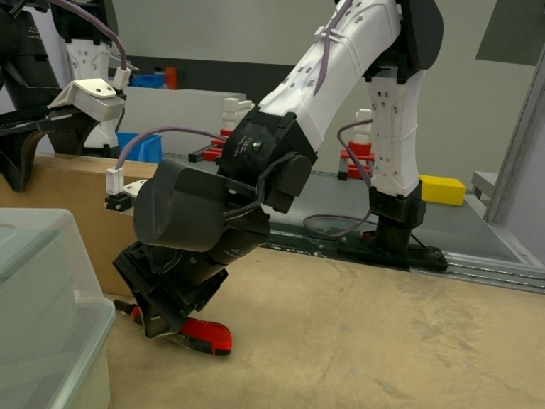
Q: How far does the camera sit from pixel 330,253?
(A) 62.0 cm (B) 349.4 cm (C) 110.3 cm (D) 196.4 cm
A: A
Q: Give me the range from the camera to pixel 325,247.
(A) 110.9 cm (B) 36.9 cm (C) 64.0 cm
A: C
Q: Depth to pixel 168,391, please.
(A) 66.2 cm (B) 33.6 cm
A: B
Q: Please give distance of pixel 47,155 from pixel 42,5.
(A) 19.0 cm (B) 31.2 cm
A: A
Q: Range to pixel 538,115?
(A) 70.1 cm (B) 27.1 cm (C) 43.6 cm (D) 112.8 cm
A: A
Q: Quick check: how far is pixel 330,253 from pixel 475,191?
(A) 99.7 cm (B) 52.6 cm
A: A
